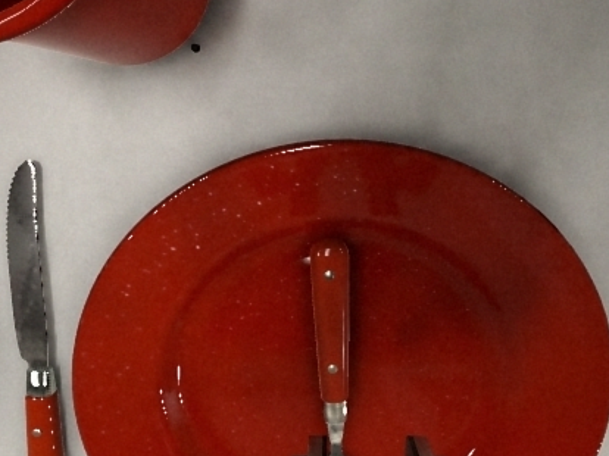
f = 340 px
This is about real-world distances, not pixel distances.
- measured distance point (x=575, y=353) to point (x=567, y=306): 1.0 inches
- point (x=533, y=68) → point (x=427, y=127) length: 2.1 inches
- point (x=390, y=75) to point (x=517, y=219) dist: 3.3 inches
- measured depth of point (x=427, y=127): 5.8 inches
